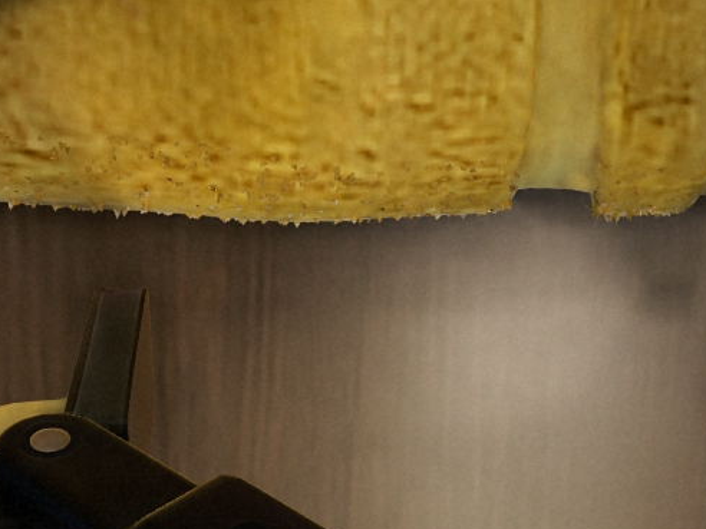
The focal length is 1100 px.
> please estimate depth for point (479, 373)
Use centimetres. Leave out the unit.
18.4
> please estimate depth for point (459, 204)
Use centimetres. Leave out the unit.
16.0
> please estimate depth for point (679, 106)
Use centimetres. Leave out the unit.
15.3
> please estimate depth for point (323, 303)
Use centimetres. Leave out the unit.
17.8
> please estimate depth for point (482, 40)
Use centimetres. Leave out the unit.
14.8
> please estimate depth for point (454, 324)
Use centimetres. Leave out the unit.
18.1
